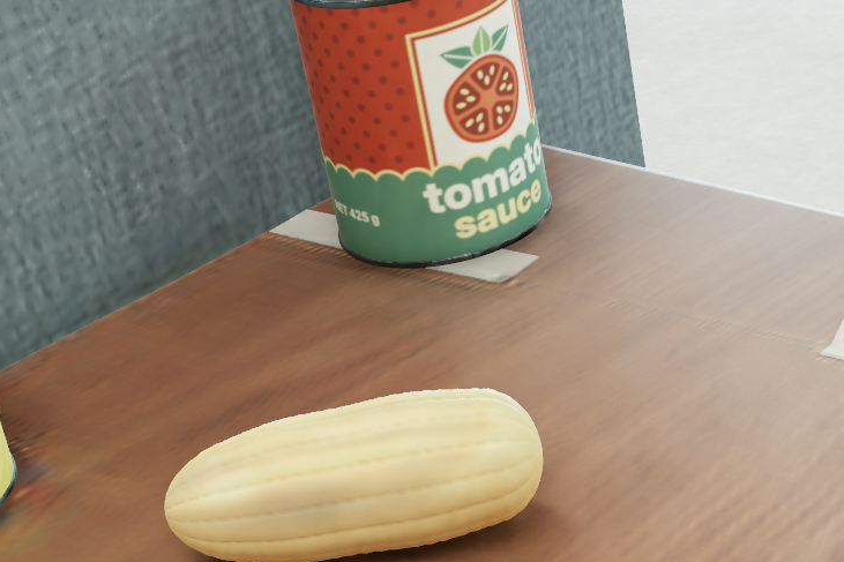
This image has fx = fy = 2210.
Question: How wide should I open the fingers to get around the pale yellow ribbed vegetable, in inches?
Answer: 1.3in

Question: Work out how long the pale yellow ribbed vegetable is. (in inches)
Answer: 3.4in

